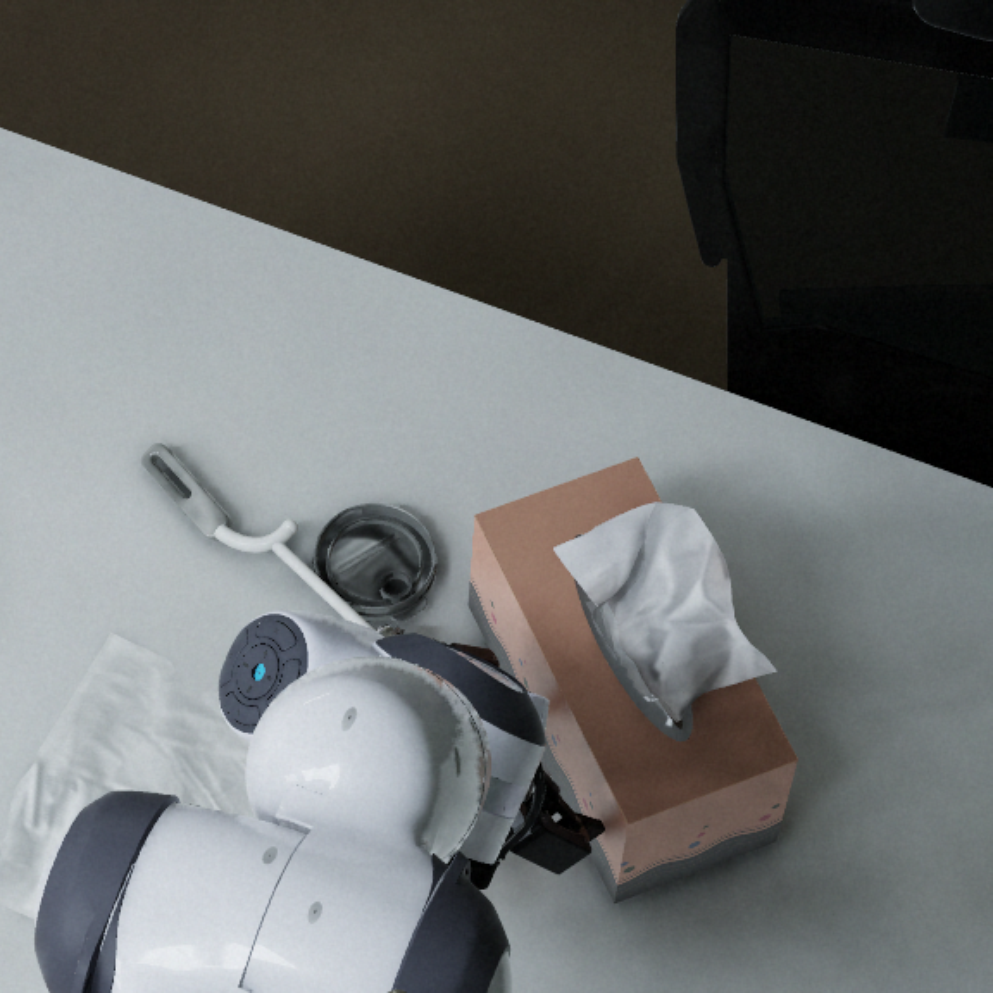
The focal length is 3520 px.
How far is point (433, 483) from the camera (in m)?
2.41
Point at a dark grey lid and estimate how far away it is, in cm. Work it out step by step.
Location: (362, 568)
Edge pixels: (336, 515), (427, 606)
Size in the image = √((427 − 336)² + (606 − 515)²) = 129 px
True size ≈ 8.9 cm
Depth = focal length × true size ÷ size in the image = 3520 × 8.9 ÷ 129 = 242.9 cm
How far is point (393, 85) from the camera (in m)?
3.46
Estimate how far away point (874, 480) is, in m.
2.41
